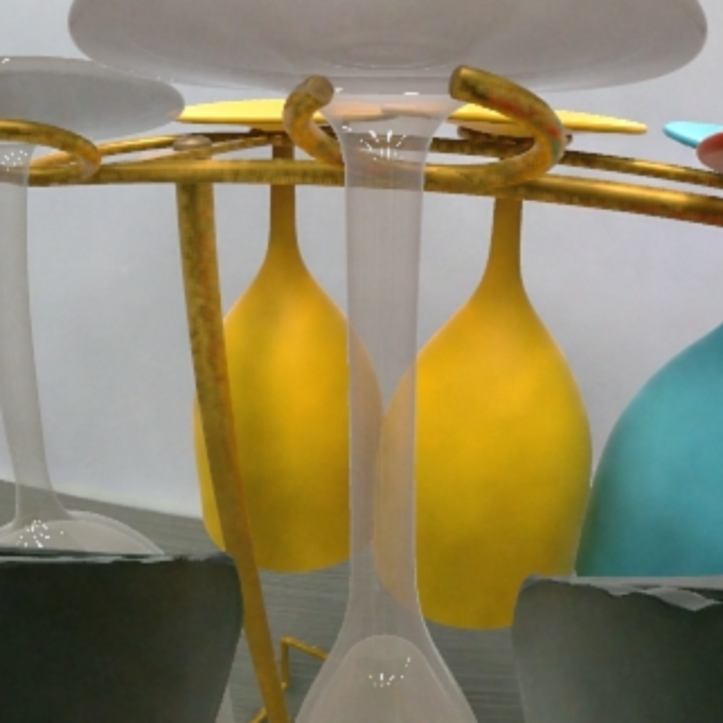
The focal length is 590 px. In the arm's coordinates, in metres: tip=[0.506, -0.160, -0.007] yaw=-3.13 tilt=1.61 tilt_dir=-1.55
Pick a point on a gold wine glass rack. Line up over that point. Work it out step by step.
Gold wine glass rack: at (233, 514)
Spot straight below the gripper: (371, 657)
Gap right in the picture ≈ -0.051 m
Gap up in the picture ≈ 0.088 m
Picture right, in the arm's axes = (cos(yaw), sin(yaw)) = (cos(-3.13), sin(-3.13)) = (-1.000, -0.012)
Picture up, in the arm's axes = (-sin(yaw), cos(yaw)) = (0.012, -1.000)
Move = gap right × picture right + gap up × picture up = -0.051 × (-1.000, -0.012) + 0.088 × (0.012, -1.000) = (0.052, -0.087) m
New position = tip + move = (0.506, -0.160) + (0.052, -0.087) = (0.558, -0.247) m
Distance to move = √(0.052² + (-0.087)²) = 0.101 m
Lined up to begin with (within 0.02 m)? 0.101 ≥ 0.02, so no
